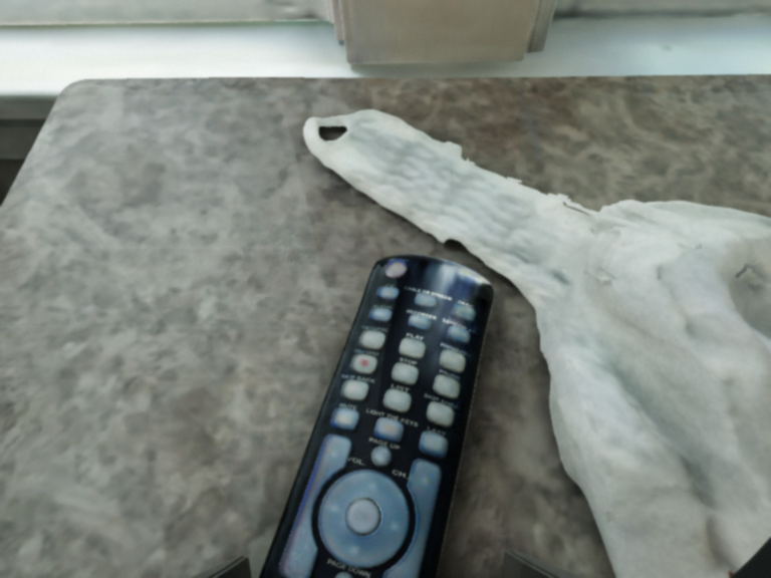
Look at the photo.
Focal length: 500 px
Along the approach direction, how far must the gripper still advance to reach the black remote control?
0.029 metres
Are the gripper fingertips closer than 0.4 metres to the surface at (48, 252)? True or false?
True
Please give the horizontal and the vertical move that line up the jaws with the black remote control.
0.007 metres right; 0.036 metres up
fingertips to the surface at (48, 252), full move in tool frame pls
0.146 metres left; 0.060 metres up; 0.113 metres forward
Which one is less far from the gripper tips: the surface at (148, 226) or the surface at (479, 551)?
The surface at (479, 551)
